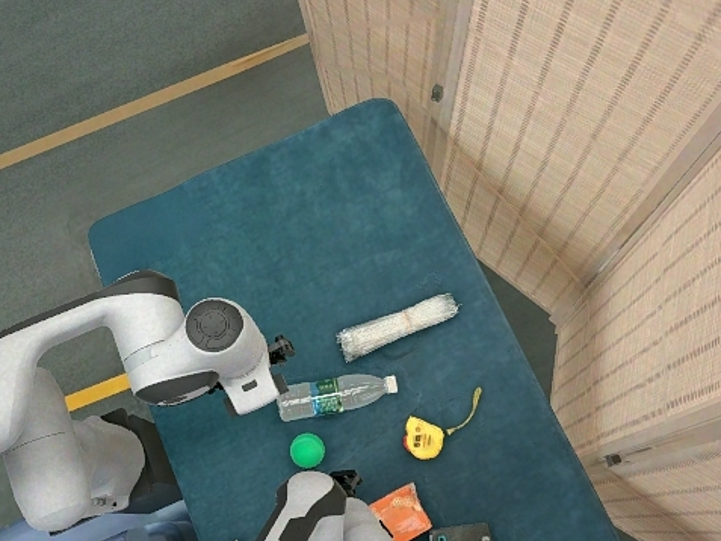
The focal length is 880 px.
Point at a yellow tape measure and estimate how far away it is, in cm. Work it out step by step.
Pixel: (425, 442)
Edge pixels: (408, 433), (441, 448)
Size in pixels = sqrt((441 - 408)^2 + (448 - 433)^2) = 36 px
Physical size ≈ 6.6 cm
Depth = focal length * physical size / size in pixels = 880 * 6.6 / 36 = 161.3 cm
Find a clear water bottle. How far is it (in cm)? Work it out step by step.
Pixel: (349, 389)
Edge pixels: (278, 405), (388, 385)
Size in pixels = sqrt((388 - 278)^2 + (405 - 385)^2) = 112 px
Physical size ≈ 20.8 cm
Depth = focal length * physical size / size in pixels = 880 * 20.8 / 112 = 163.4 cm
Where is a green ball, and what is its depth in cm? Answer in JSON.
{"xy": [307, 446], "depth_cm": 160.1}
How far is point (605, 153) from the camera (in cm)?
151.3
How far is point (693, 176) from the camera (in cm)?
133.3
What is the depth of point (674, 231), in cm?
139.3
